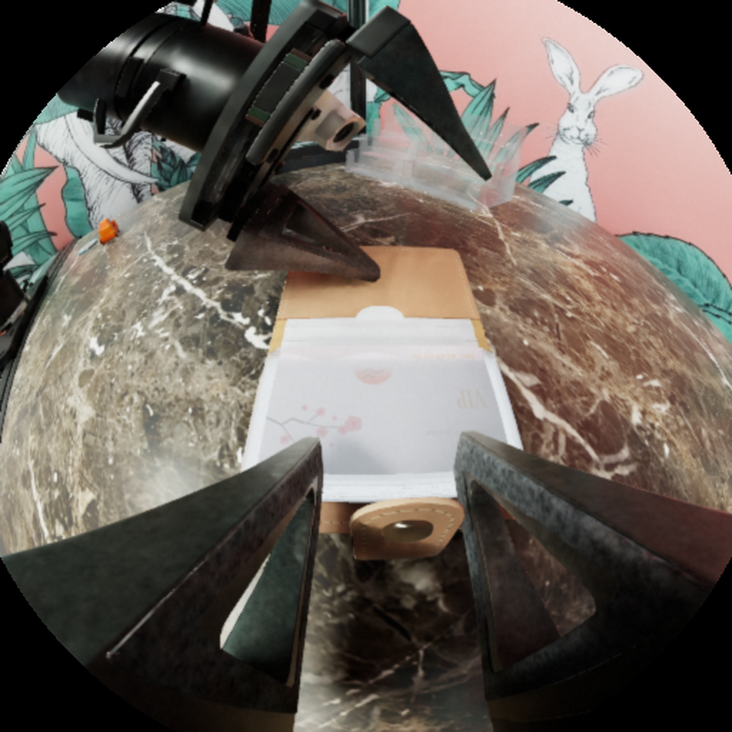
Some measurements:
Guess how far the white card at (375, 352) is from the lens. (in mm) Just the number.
115

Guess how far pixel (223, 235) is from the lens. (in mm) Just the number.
213

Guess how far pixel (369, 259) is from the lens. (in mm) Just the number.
151

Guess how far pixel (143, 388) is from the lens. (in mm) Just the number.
116

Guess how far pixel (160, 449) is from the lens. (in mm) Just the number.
97

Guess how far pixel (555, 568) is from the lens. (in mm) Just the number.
68

